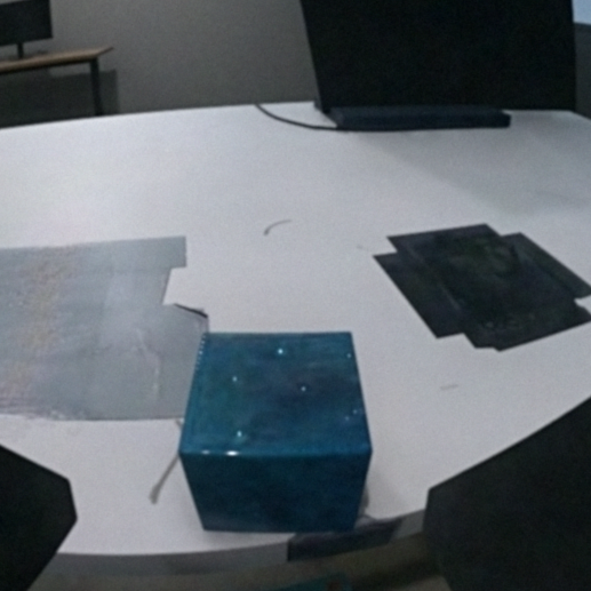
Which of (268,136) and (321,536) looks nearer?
(321,536)

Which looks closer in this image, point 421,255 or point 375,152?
point 421,255

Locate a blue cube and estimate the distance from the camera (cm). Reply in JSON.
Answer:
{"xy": [239, 458], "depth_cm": 13.2}

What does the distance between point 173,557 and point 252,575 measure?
0.80 metres

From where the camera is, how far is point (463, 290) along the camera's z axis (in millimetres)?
298

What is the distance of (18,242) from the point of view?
1.139 ft

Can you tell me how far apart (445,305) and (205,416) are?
0.19 metres

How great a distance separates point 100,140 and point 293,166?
31.9 cm

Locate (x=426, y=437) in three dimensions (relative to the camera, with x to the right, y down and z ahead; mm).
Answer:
(61, 68, 203)

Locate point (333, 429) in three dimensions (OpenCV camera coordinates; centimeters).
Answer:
(1.2, 4.2, 13.9)

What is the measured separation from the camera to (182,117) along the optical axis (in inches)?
28.03

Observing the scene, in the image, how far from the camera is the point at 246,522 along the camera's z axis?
0.16 metres

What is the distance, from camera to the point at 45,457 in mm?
184

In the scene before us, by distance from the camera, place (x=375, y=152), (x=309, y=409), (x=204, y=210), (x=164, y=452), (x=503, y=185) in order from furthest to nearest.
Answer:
(x=375, y=152) → (x=503, y=185) → (x=204, y=210) → (x=164, y=452) → (x=309, y=409)

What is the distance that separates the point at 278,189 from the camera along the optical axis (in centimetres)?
44.6

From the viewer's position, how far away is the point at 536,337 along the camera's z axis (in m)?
0.25

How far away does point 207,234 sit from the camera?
366 millimetres

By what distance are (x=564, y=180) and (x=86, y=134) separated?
0.69 metres
